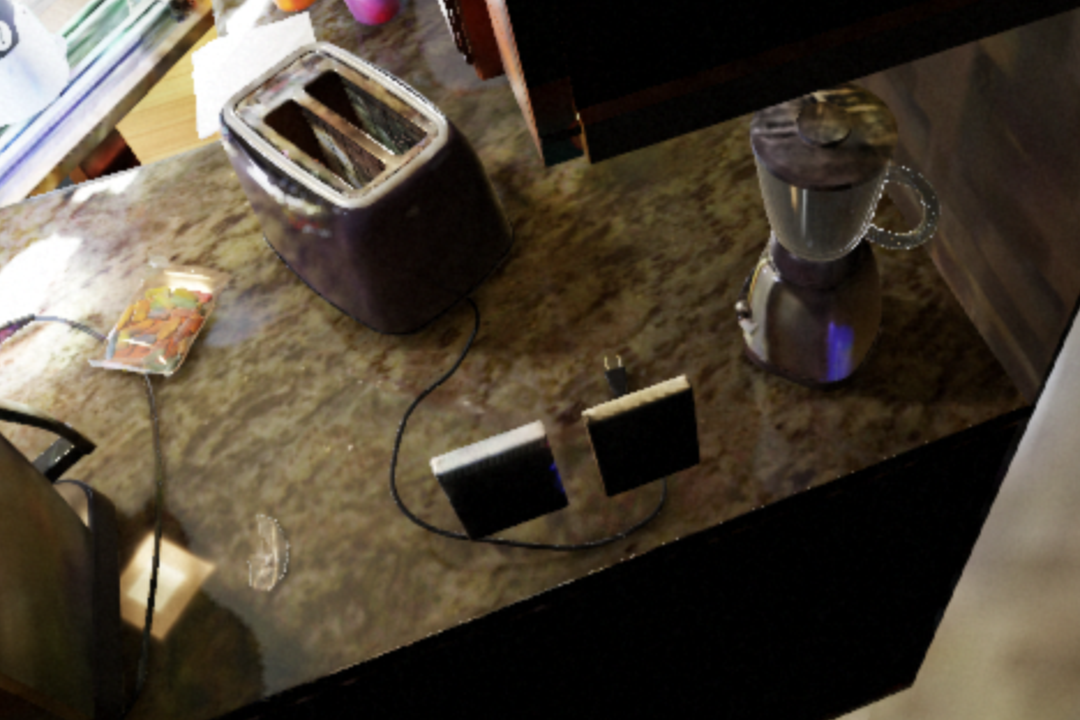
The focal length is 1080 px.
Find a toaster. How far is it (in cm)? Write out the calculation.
Location: (375, 169)
Endpoints: (266, 69), (461, 303)
Apparent size = sqrt((461 - 266)^2 + (303 - 69)^2) = 305 px
Physical size: about 28.7 cm
Distance from the camera = focal length * physical size / apparent size = 1080 * 28.7 / 305 = 101.6 cm
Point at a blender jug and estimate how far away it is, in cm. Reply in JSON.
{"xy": [831, 201], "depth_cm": 78.2}
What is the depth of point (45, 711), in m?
0.80
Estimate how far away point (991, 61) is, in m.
0.82
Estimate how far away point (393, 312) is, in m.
1.01
